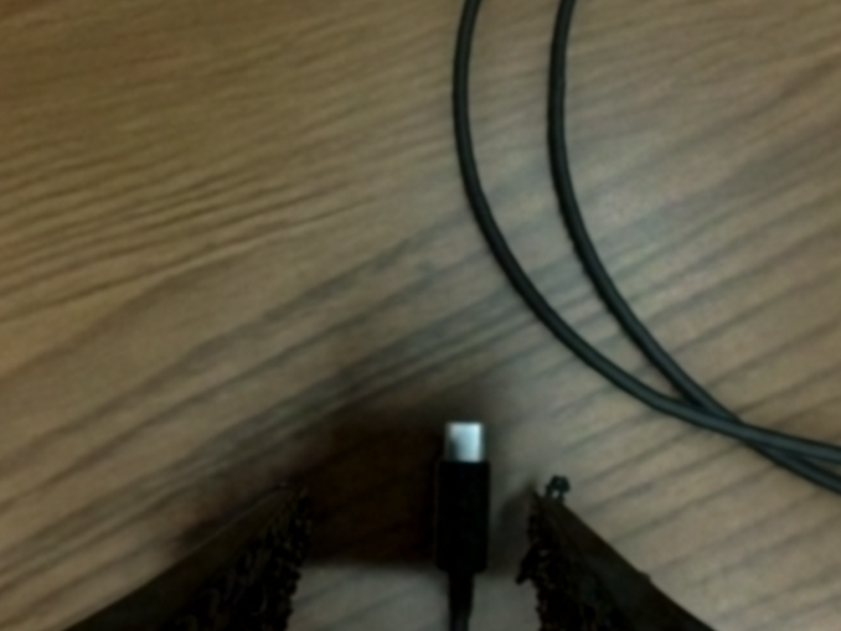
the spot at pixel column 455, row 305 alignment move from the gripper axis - 0.01 meters to the right; 0.03 meters up
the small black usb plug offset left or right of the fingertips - 0.01 meters to the right
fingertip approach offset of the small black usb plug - 0.01 meters
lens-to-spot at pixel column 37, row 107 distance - 0.12 meters
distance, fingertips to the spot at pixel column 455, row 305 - 0.05 meters
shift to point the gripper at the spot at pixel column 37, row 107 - 0.10 meters to the left; 0.07 meters up
